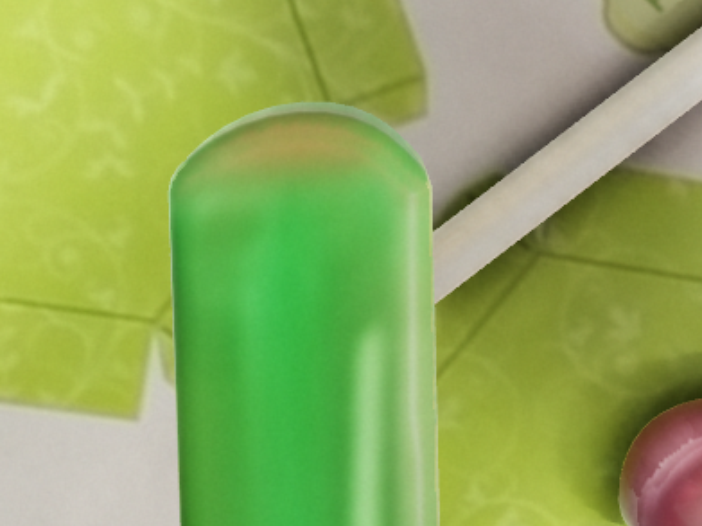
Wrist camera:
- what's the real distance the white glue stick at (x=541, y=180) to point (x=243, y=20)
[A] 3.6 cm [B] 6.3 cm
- B
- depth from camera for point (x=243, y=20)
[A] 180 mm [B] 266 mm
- B
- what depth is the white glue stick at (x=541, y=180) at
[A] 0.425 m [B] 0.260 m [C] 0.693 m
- B
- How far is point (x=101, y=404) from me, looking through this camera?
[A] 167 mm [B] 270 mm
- B
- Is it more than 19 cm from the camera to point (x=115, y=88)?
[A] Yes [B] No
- A
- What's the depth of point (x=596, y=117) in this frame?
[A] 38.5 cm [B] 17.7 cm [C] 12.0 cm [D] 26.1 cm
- D
